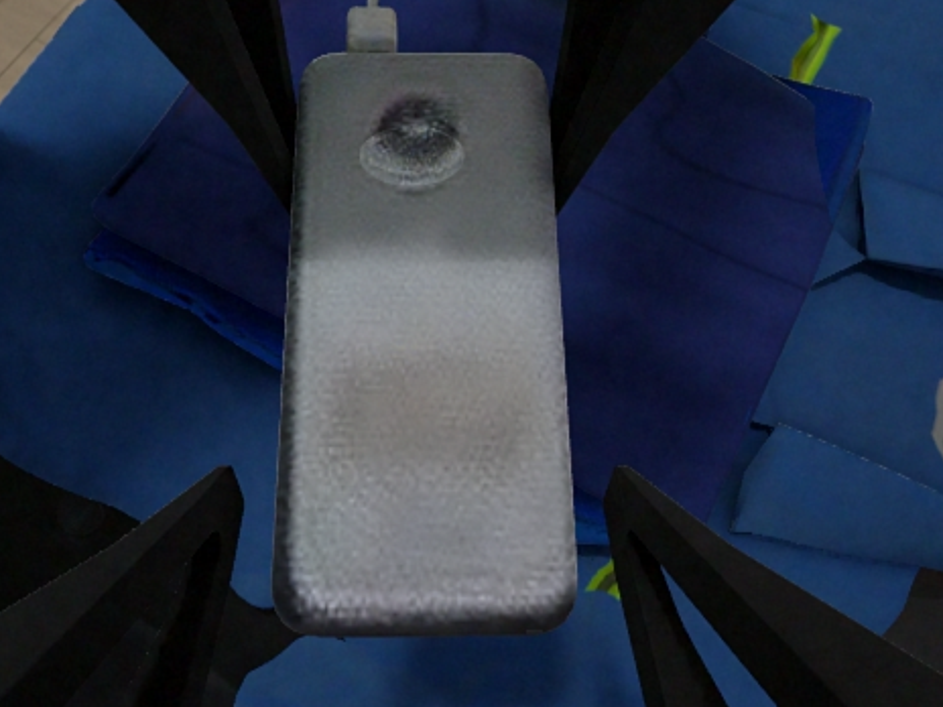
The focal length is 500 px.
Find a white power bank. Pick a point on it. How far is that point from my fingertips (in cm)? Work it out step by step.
Where the fingertips would meet: at (423, 484), depth ≈ 12.0 cm
White power bank: at (468, 297), depth ≈ 12.4 cm
Forward = object depth - fingertip depth = 12.4 - 12.0 = 0.4 cm
Right of the fingertips ≈ 1.1 cm
Down from the fingertips ≈ -4.6 cm
Straight-line distance = sqrt(forward^2 + right^2 + down^2) = sqrt(0.4^2 + 1.1^2 + (-4.6)^2) = 4.7 cm
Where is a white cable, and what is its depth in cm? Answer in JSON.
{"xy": [379, 35], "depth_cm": 14.7}
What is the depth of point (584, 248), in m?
0.273
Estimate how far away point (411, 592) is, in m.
0.110
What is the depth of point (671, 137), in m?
0.288
